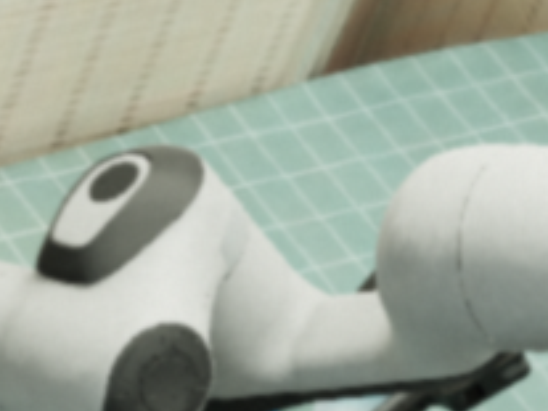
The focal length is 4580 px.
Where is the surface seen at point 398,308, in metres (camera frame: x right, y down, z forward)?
(0.066, 0.055, 2.449)

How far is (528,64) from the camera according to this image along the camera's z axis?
12.288 feet

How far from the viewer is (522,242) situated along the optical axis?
2373 mm

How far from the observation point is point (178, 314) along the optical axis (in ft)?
8.285

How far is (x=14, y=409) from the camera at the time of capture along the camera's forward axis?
2.566 metres

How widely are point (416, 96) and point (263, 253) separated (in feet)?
3.492

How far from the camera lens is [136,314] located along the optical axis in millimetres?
2517

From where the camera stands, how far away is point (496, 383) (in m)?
2.960

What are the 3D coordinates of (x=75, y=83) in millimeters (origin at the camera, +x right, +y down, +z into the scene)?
(-149, -92, 3453)

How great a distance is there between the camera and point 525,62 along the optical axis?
12.294 ft

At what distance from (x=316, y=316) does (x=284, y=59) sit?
1.019 m

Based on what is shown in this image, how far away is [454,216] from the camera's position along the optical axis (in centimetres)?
240.4

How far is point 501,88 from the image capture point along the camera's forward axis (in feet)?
12.165

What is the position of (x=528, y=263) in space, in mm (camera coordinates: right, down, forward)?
(132, 30, 2372)
